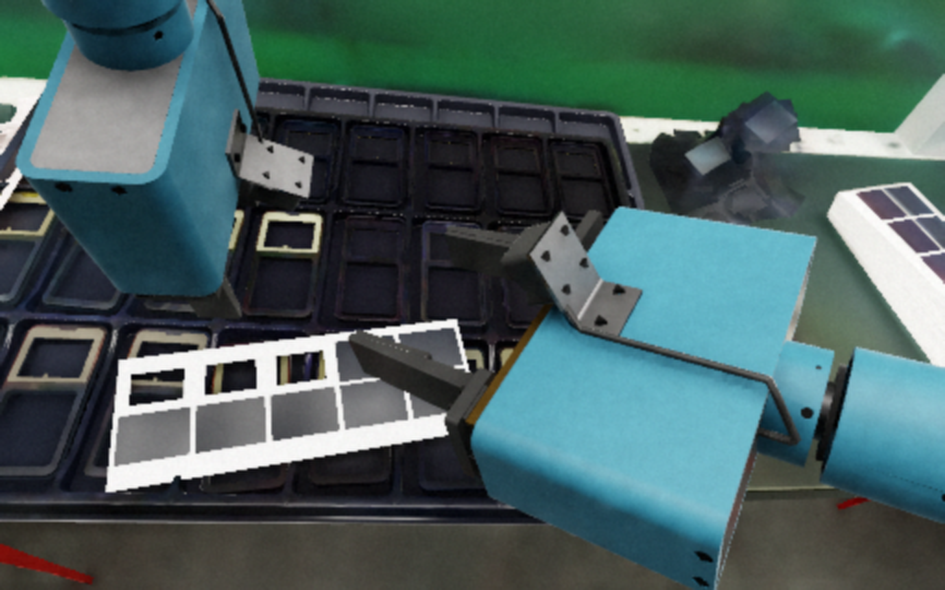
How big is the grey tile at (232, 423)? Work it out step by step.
Physical span ≈ 4.1 cm
Edges: (196, 429), (265, 419)
Apparent span = sqrt((265 - 196)^2 + (429 - 419)^2) = 70 px
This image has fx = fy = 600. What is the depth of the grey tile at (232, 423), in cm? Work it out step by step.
Distance = focal length * physical span / apparent span = 600 * 4.1 / 70 = 35.1 cm
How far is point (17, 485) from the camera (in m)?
0.347
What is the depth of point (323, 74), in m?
0.672
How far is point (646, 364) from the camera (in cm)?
21.0
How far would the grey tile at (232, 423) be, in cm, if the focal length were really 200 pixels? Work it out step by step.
Distance = focal length * physical span / apparent span = 200 * 4.1 / 70 = 11.7 cm
